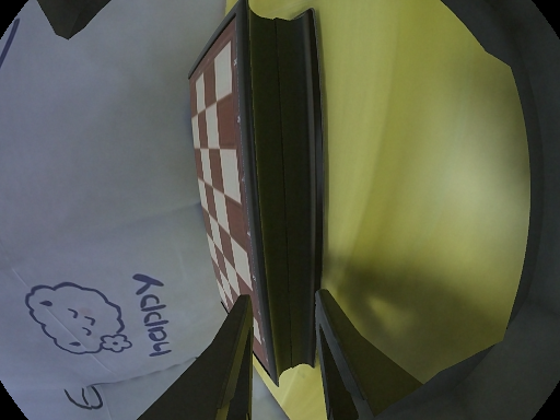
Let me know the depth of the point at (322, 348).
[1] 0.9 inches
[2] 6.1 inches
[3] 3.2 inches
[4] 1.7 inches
[3] 3.2 inches

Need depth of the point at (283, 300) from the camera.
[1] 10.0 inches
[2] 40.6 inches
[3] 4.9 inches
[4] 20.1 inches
[3] 4.9 inches

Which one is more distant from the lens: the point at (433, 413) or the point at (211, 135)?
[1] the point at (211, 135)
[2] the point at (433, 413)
[1] the point at (211, 135)

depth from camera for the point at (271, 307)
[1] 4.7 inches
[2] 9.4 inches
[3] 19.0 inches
[1] 4.7 inches

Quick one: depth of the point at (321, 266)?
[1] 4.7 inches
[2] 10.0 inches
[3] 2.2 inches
[1] 4.7 inches

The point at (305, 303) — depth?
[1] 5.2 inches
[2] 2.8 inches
[1] 5.2 inches

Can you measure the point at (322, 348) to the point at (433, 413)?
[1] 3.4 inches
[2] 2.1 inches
[1] 3.4 inches

